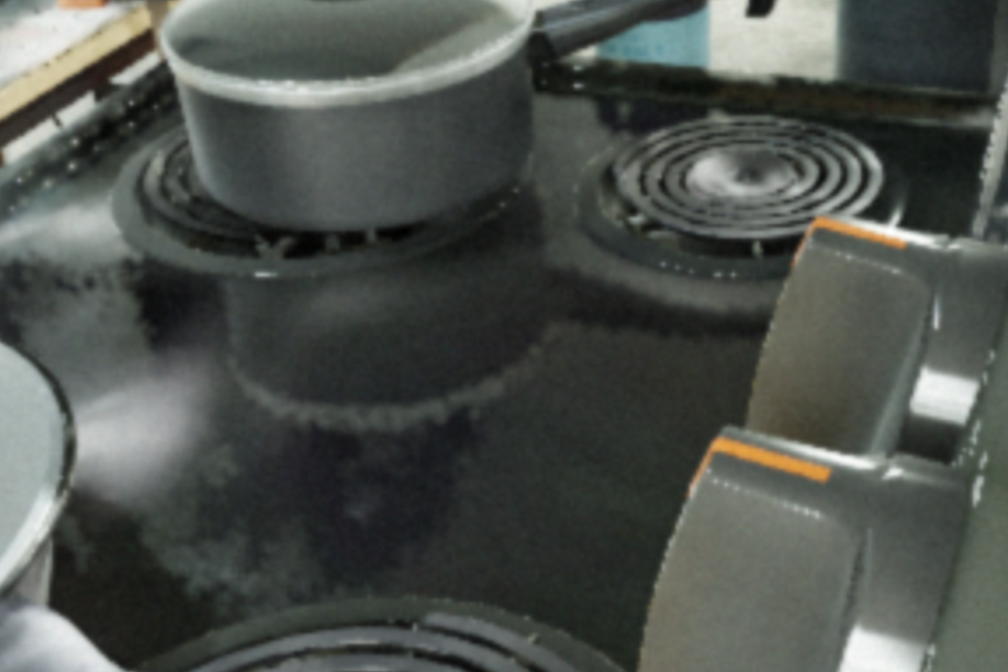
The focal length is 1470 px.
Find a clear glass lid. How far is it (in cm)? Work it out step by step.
Location: (428, 1)
Endpoints: (168, 12), (535, 12)
Span in pixels = 535 - 168 = 367 px
Real span ≈ 19.2 cm
Depth = focal length × real span / span in pixels = 1470 × 19.2 / 367 = 76.9 cm
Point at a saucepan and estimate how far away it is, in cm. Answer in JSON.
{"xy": [393, 166], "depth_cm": 72.7}
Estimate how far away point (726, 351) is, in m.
0.676
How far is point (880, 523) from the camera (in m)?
0.193
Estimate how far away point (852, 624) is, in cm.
18.6
